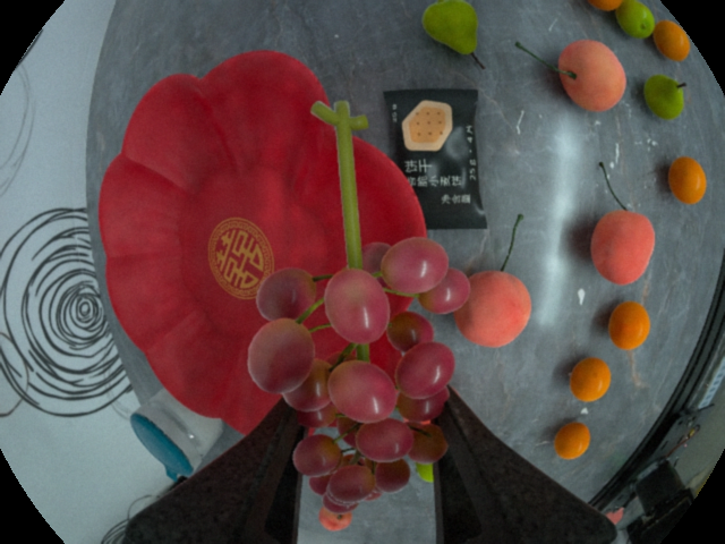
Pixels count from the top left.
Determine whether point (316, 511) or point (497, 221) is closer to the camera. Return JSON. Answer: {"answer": "point (497, 221)"}
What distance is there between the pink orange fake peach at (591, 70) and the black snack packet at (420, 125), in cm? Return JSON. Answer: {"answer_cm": 10.1}
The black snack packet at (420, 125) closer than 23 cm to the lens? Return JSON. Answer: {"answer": true}
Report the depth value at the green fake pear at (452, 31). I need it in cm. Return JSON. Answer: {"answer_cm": 9.9}
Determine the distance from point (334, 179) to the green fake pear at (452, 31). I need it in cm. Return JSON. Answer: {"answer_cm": 10.3}
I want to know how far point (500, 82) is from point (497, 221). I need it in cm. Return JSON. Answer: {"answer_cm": 8.4}
